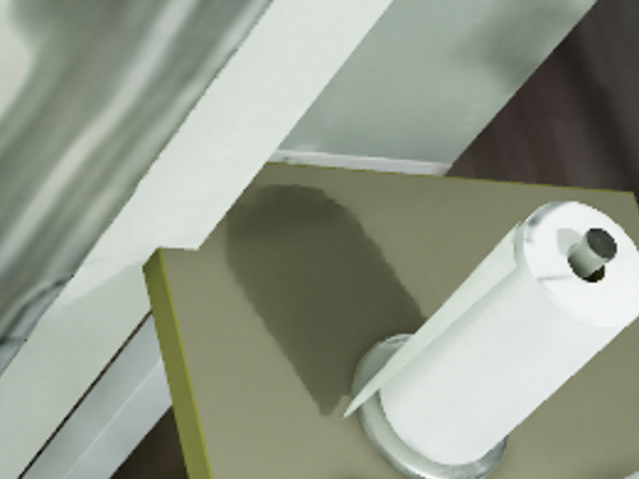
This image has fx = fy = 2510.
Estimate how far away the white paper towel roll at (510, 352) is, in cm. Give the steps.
Actual size: about 13.9 cm
Opposite edges: (452, 294), (550, 392)
Size in pixels = sqrt((550 - 452)^2 + (392 - 294)^2) = 139 px
Distance = focal length * actual size / size in pixels = 2510 * 13.9 / 139 = 251.0 cm
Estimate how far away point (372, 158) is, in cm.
392.9
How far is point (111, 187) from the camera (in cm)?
231.2
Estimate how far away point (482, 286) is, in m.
2.369
